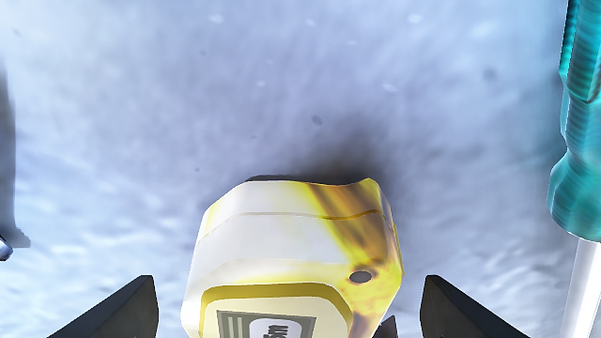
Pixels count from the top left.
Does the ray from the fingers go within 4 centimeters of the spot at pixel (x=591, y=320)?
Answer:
Nope.
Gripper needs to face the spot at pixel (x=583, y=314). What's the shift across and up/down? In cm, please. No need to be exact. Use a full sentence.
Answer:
The planar move that aligns the end effector with the spot at pixel (x=583, y=314) is 8 centimeters right and 1 centimeter down.
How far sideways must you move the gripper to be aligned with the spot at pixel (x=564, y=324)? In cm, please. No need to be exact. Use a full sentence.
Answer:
Lining my fingers up with the spot at pixel (x=564, y=324) takes a sideways move of 8 centimeters right.
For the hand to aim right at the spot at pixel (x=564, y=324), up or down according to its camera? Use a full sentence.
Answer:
As shown by the wrist cam, the gripper reaches the spot at pixel (x=564, y=324) in aim by moving down.
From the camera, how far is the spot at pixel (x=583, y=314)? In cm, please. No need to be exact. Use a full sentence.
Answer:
The spot at pixel (x=583, y=314) appears at a camera distance of 13 centimeters.
